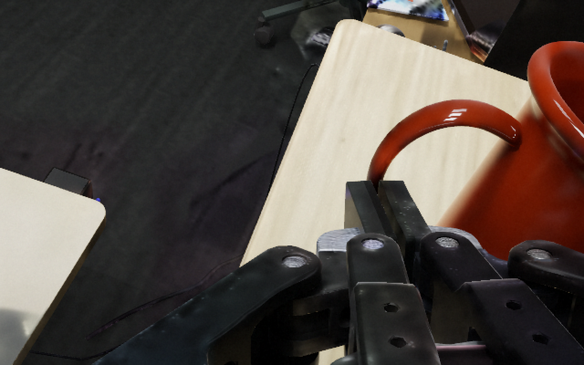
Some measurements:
Q1. What's the depth of pixel <54, 353> in this frame?
[A] 5.7 ft [B] 3.9 ft
A1. [B] 3.9 ft

Q2. which is nearer, pixel <48, 130> or pixel <544, 154>
[A] pixel <48, 130> [B] pixel <544, 154>
A2. [B] pixel <544, 154>

Q3. If you measured straight from pixel <169, 244> to pixel <544, 154> with a ruler, what would you get?
[A] 8.8 ft [B] 4.4 ft
A3. [B] 4.4 ft

Q4. Could you tell me how far apart pixel <54, 353> and pixel <48, 130> really are?
[A] 4.3 ft [B] 2.1 ft
A4. [B] 2.1 ft

Q5. need distance pixel <72, 334> to pixel <171, 289>
[A] 1.2 ft [B] 0.8 ft
A5. [B] 0.8 ft

Q6. Quick one: depth of pixel <171, 289>?
[A] 4.4 ft [B] 2.3 ft
A6. [A] 4.4 ft

